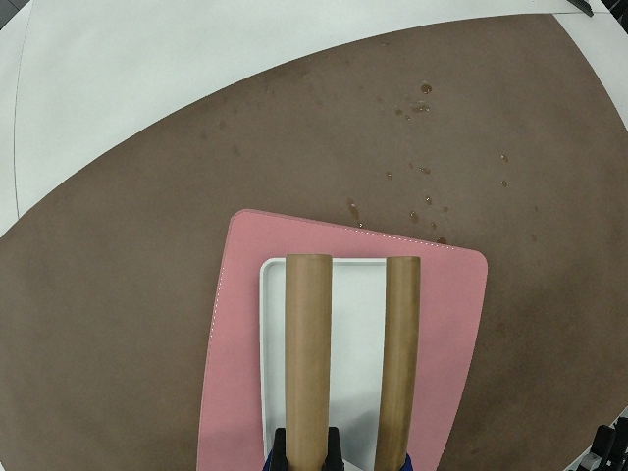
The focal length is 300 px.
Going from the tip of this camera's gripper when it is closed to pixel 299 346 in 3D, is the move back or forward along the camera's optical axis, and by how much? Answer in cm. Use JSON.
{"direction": "back", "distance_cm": 2.2}

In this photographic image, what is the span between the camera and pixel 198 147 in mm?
354

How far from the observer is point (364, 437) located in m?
0.208

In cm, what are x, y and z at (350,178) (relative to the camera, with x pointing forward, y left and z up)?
(34.7, -4.3, 6.7)

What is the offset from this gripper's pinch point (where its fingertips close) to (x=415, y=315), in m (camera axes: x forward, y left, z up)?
(0.007, -0.044, 0.057)

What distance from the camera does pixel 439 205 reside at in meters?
0.343

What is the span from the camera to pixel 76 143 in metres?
0.360

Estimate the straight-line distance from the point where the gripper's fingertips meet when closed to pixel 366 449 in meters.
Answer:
0.138

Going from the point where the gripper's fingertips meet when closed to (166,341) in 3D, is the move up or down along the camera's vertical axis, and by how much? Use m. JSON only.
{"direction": "down", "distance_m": 0.040}

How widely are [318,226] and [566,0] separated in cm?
87.6

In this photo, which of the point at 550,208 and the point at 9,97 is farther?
the point at 9,97

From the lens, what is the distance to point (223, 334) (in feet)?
0.755

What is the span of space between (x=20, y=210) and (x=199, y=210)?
0.370 m

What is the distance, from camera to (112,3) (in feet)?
1.310

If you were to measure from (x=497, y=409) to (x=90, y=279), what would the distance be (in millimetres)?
579

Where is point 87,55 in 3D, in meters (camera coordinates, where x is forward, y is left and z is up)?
(0.382, 0.417, 0.332)

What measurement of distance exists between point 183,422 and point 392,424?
324mm

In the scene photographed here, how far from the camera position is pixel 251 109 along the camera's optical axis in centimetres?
36.0

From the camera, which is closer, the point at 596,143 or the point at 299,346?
the point at 299,346

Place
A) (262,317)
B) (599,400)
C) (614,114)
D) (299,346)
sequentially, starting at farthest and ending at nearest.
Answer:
1. (614,114)
2. (599,400)
3. (262,317)
4. (299,346)

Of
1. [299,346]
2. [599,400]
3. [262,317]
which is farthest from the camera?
[599,400]

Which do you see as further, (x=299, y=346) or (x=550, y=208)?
(x=550, y=208)

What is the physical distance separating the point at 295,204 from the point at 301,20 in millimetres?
291

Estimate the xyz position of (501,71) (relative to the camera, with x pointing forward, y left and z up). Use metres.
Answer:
(0.368, -0.297, 0.259)

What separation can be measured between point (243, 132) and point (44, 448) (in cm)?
66.7

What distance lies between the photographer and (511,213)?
0.342 meters

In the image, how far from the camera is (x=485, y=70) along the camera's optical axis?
1.206 feet
